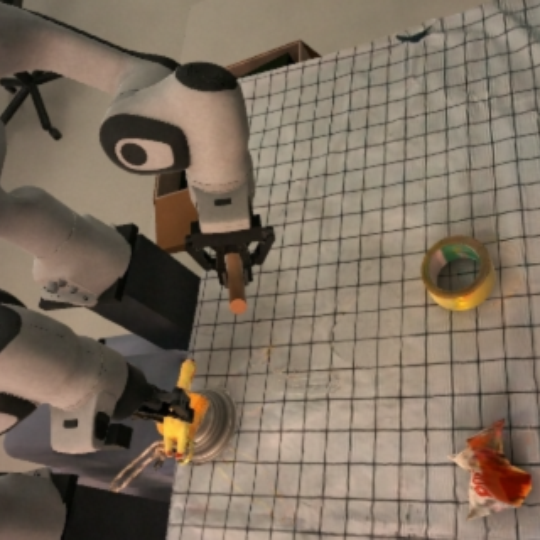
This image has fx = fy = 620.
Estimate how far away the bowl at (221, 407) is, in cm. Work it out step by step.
Physical size ≈ 11.4 cm
Edge pixels: (212, 460), (216, 388)
Size in the image = √((216 - 212)² + (460 - 388)²) = 72 px
Distance from the camera = focal length · physical size / size in the image = 620 · 11.4 / 72 = 98.2 cm
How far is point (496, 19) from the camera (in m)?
1.139
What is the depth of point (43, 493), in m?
1.026
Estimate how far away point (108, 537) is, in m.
1.110
